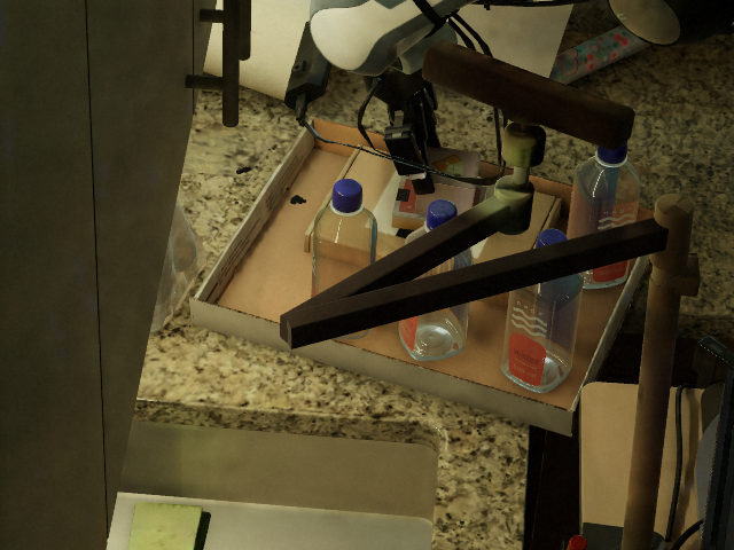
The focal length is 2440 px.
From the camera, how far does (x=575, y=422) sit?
2.385 metres

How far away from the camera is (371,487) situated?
2.470m

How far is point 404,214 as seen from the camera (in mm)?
2555

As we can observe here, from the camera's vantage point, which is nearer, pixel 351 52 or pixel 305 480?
pixel 351 52

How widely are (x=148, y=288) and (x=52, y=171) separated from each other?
1.473 feet

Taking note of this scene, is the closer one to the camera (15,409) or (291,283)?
(15,409)

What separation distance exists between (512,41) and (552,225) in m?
0.245

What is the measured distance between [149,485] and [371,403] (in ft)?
0.833

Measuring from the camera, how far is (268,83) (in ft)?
8.849

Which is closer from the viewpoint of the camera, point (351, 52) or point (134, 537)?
point (351, 52)

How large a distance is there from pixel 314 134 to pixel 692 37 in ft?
1.719

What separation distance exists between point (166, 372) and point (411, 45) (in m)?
0.421

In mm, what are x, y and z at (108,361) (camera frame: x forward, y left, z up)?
(1429, 151, -51)

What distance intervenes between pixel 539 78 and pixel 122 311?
1.782 feet

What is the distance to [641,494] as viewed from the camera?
211.9 cm

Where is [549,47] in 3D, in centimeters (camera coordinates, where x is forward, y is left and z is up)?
(272.9, -20.4, 25.4)

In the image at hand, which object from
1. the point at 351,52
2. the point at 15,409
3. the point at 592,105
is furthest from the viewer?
the point at 351,52

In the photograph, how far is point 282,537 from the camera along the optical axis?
2466 mm

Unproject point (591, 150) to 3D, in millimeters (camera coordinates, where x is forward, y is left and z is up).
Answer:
(2725, -250, 139)

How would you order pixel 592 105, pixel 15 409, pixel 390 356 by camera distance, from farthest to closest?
pixel 390 356 → pixel 592 105 → pixel 15 409

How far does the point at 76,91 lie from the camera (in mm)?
1217

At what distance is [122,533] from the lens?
2461 millimetres

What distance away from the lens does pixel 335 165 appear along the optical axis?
2681 mm
